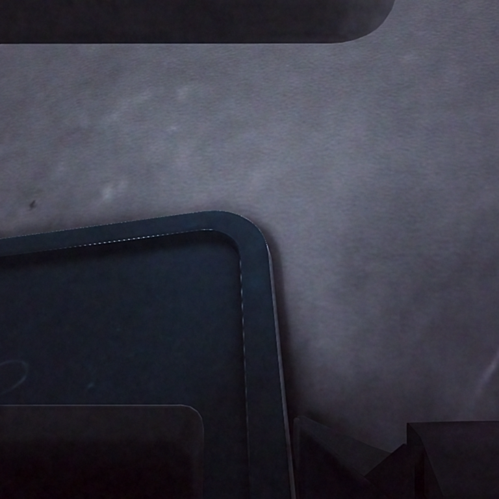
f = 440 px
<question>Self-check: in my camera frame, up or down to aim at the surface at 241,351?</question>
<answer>up</answer>
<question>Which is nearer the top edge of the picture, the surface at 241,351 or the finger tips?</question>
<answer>the surface at 241,351</answer>
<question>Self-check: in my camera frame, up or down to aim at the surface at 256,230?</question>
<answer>up</answer>
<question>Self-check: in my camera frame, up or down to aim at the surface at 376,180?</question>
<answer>up</answer>
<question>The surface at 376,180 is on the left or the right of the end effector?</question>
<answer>right</answer>
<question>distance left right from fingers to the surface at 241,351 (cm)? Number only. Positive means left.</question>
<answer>-0.3</answer>
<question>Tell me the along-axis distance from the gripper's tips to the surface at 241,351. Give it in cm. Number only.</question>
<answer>1.8</answer>
